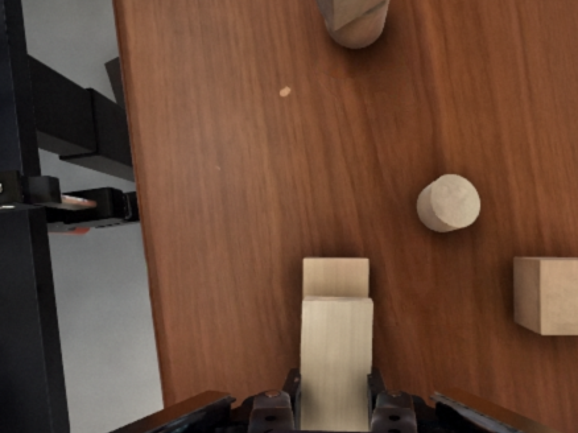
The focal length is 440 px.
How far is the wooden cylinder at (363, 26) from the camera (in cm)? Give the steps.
Actual size ≈ 2.7 cm
Endpoints: (332, 38), (385, 18)
Apparent size = √((385 − 332)² + (38 − 18)²) = 57 px
Depth = focal length × actual size ÷ apparent size = 440 × 2.7 ÷ 57 = 20.8 cm
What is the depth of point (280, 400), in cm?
14.1
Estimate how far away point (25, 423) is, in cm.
25.5
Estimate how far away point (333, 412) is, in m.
0.179
